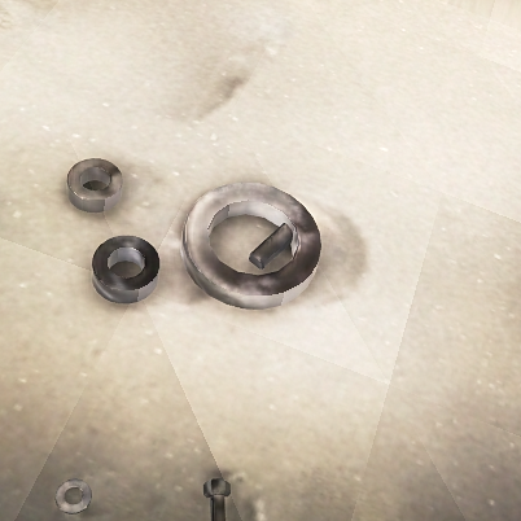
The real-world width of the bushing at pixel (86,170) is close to 26 millimeters.
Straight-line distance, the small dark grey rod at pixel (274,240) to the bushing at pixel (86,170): 96 millimeters.
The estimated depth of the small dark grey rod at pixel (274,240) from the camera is 422 millimeters.
